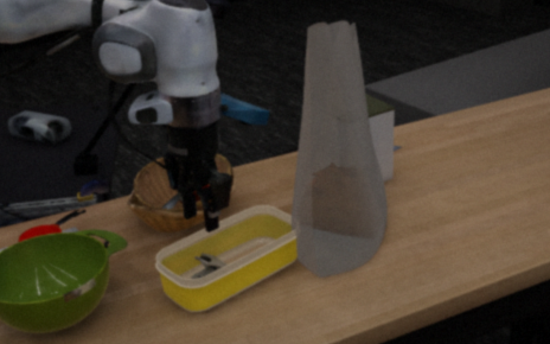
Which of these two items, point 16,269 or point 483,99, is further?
point 483,99

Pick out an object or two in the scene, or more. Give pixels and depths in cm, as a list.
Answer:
- yellow plastic container (261, 241): 133.8 cm
- translucent plastic bag (339, 230): 119.5 cm
- green bowl (53, 267): 124.6 cm

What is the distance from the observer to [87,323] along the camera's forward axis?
1.166 metres

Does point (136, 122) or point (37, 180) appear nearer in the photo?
point (136, 122)

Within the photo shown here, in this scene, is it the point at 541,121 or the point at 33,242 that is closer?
the point at 33,242

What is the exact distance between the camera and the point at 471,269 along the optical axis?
122.7 cm

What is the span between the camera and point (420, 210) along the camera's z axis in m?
1.405

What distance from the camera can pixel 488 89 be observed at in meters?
2.579

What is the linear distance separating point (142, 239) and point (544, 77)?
1824mm

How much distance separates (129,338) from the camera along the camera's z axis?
112.7 centimetres

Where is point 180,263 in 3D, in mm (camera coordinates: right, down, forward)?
(-154, 150, 1242)

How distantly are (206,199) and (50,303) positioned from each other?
0.263m

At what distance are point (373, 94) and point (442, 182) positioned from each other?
1164 millimetres

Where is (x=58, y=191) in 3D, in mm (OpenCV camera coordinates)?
(-559, 50, 1975)

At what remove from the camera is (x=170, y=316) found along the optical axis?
1.169 m

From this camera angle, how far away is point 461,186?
1.477 m

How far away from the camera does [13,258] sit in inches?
47.82

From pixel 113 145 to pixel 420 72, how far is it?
1.182 m
